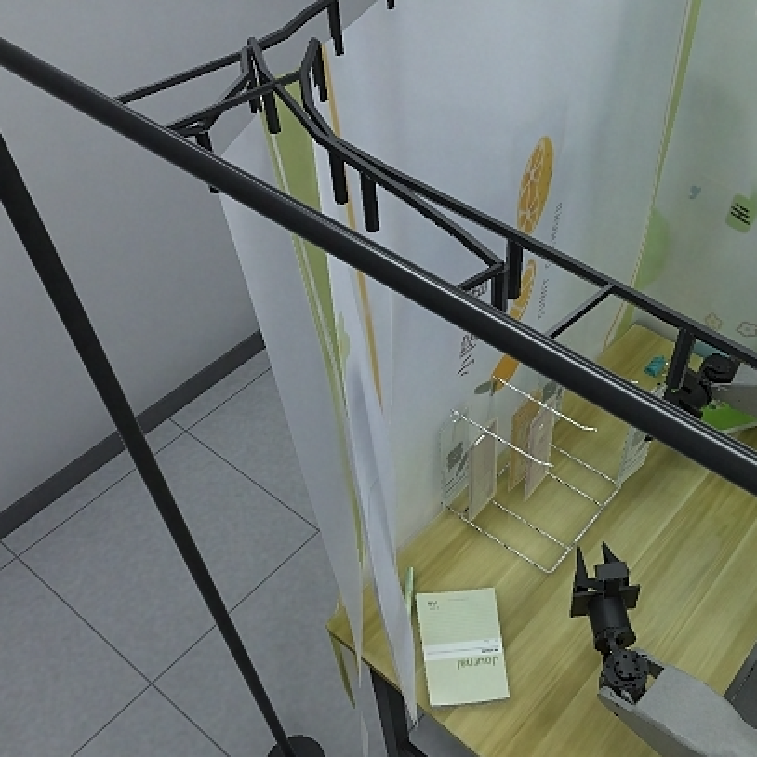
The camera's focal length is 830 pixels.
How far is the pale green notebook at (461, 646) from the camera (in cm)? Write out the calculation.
True size ≈ 20.6 cm
Endpoints: (454, 591), (470, 706)
Size in pixels = √((470 - 454)² + (706 - 591)²) = 116 px
Depth = focal length × true size / size in pixels = 830 × 20.6 / 116 = 147.4 cm
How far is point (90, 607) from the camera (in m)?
2.26
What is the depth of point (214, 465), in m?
2.57
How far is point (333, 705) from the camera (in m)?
2.11
